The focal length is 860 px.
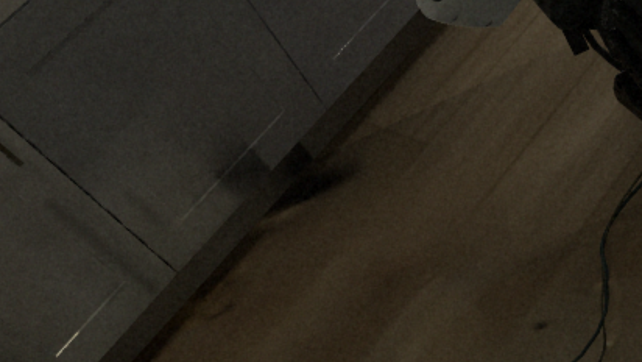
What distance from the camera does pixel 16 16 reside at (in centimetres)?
150.6

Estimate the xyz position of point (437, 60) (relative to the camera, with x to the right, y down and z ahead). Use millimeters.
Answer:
(276, -285, 2042)

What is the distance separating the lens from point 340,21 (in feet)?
6.163

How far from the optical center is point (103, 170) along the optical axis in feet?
5.434

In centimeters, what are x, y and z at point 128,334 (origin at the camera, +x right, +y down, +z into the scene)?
(-38.2, 31.8, 186.5)

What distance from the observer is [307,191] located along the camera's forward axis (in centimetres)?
196.4

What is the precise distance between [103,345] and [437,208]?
2.260ft

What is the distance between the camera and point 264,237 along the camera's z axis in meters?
1.934

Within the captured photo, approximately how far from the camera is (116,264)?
1719mm

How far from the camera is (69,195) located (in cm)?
163.3

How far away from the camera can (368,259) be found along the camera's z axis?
1727mm

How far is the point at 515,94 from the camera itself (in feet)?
5.993

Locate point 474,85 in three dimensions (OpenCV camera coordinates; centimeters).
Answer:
(34.3, -21.6, 191.5)
